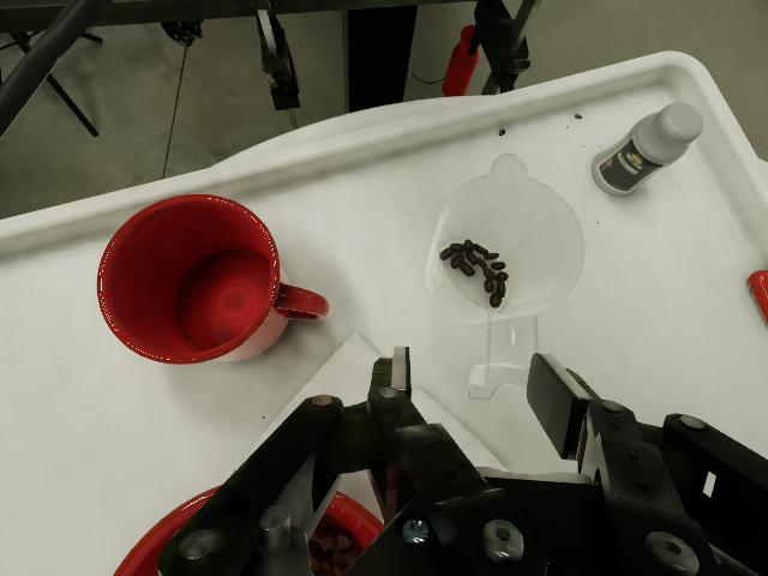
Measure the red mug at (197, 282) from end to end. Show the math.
Physical size ≈ 9.0 cm
Edges: (110, 329), (274, 242)
Size in the image = √((274 − 110)² + (329 − 242)²) = 186 px
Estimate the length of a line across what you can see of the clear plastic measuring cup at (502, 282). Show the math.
Physical size ≈ 7.1 cm
Edges: (430, 247), (554, 307)
Size in the image = √((554 − 430)² + (307 − 247)²) = 138 px
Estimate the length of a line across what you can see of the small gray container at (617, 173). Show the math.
Physical size ≈ 3.6 cm
Edges: (632, 128), (664, 169)
Size in the image = √((664 − 632)² + (169 − 128)²) = 52 px
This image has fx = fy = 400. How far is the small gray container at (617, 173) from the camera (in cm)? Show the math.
Distance = focal length × physical size / size in the image = 400 × 3.6 / 52 = 27.7 cm
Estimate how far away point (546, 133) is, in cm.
33.1
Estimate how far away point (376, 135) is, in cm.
29.1
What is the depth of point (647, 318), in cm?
30.1
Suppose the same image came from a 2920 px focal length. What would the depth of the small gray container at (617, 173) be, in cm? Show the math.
Distance = focal length × physical size / size in the image = 2920 × 3.6 / 52 = 202.2 cm
